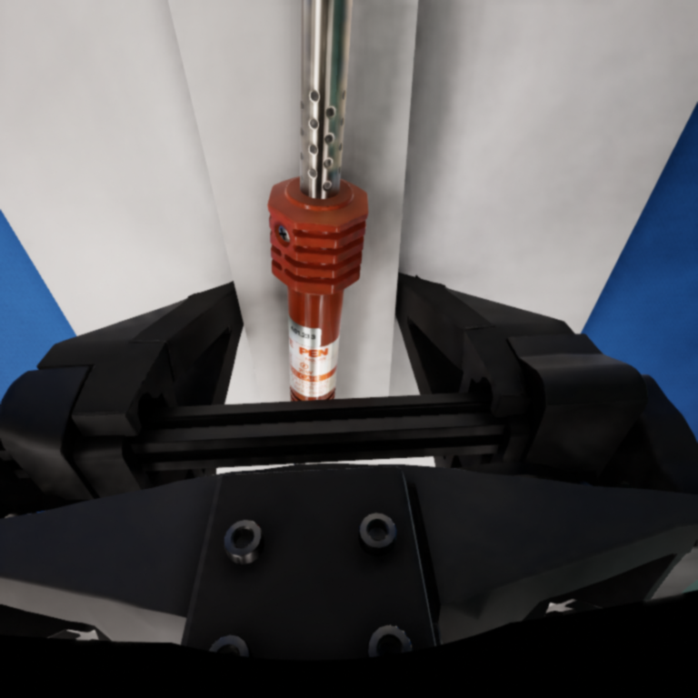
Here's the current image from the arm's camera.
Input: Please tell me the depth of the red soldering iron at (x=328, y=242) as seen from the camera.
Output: Looking through the camera, the red soldering iron at (x=328, y=242) is about 4.2 inches away.
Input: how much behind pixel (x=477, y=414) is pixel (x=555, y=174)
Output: Measured from the camera, pixel (x=555, y=174) sits behind pixel (x=477, y=414) by 2.0 inches.
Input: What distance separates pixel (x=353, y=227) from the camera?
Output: The estimated depth of pixel (x=353, y=227) from the camera is 4.3 inches.
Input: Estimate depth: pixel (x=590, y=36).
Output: The distance from the camera to pixel (x=590, y=36) is 4.6 inches.
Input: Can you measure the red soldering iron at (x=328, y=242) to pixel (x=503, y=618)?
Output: A string stretched from the red soldering iron at (x=328, y=242) to pixel (x=503, y=618) would measure 3.2 inches.
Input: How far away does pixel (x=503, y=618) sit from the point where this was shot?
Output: The range from the camera to pixel (x=503, y=618) is 2.3 inches.
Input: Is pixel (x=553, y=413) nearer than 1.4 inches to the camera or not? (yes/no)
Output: No.
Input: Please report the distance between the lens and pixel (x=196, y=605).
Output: Seen from the camera, pixel (x=196, y=605) lies at a depth of 1.8 inches.
